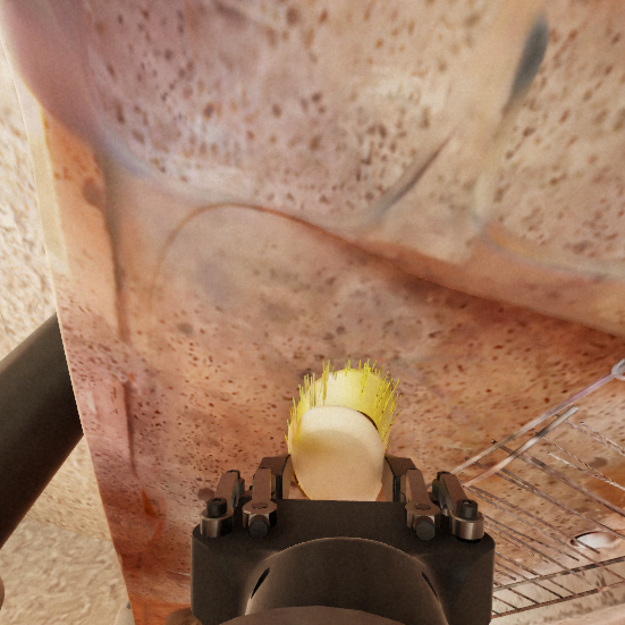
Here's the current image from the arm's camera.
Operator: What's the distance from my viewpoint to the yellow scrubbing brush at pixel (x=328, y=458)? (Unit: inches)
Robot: 7.7 inches
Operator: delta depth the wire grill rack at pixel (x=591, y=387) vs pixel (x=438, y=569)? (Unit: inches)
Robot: 3.7 inches
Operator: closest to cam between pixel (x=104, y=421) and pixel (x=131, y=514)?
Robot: Pixel (x=104, y=421)
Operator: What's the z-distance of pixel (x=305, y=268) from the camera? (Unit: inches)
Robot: 7.5 inches
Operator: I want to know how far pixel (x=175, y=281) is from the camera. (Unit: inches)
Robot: 8.0 inches
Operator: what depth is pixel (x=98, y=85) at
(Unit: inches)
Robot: 6.2 inches
